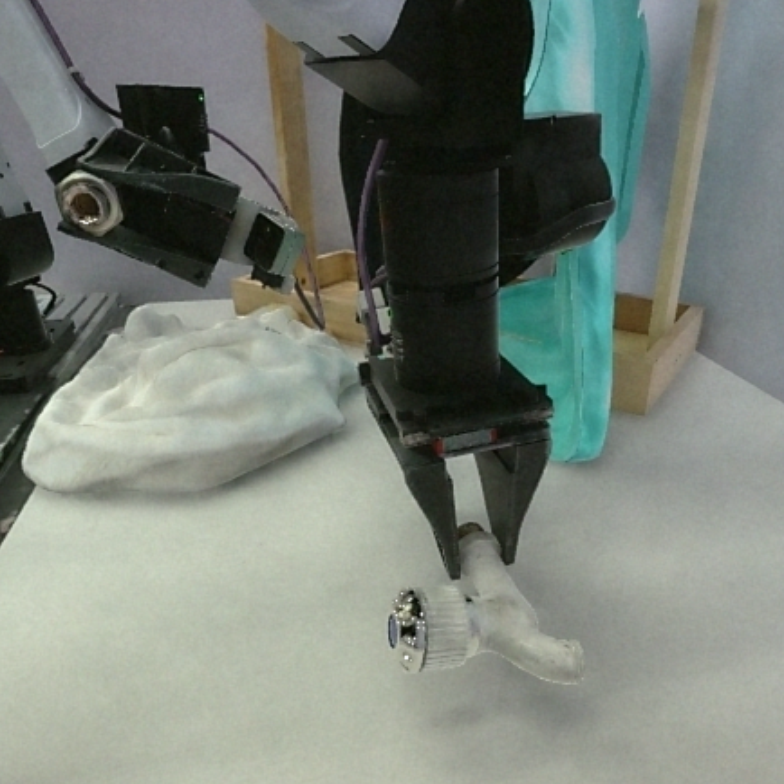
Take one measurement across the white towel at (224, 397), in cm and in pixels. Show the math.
True size ≈ 25.3 cm
Edges: (49, 401), (337, 396)
Size in pixels = √((337 − 49)² + (401 − 396)²) = 288 px
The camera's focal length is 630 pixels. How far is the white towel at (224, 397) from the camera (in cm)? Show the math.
Distance from the camera = focal length × true size ÷ size in pixels = 630 × 25.3 ÷ 288 = 55.3 cm
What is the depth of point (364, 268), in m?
0.338
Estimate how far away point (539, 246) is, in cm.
30.3
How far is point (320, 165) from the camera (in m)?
0.979
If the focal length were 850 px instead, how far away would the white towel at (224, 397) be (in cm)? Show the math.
Distance from the camera = focal length × true size ÷ size in pixels = 850 × 25.3 ÷ 288 = 74.7 cm
